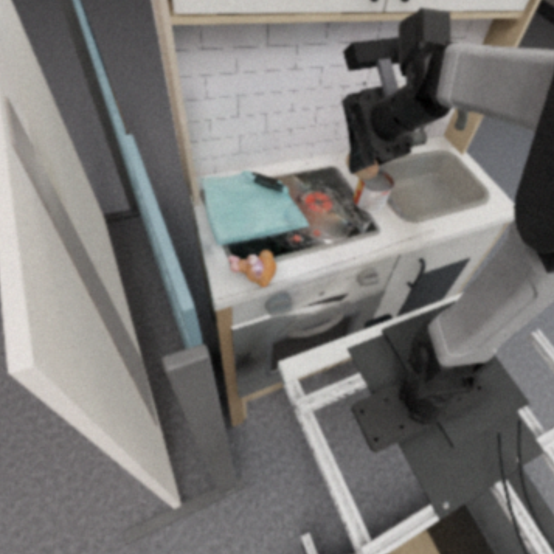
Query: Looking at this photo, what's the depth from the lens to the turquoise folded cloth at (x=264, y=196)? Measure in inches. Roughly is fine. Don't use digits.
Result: twenty-nine inches
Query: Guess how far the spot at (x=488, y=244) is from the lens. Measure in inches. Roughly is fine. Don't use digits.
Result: thirty-three inches
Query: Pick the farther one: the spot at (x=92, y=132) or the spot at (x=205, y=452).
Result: the spot at (x=92, y=132)
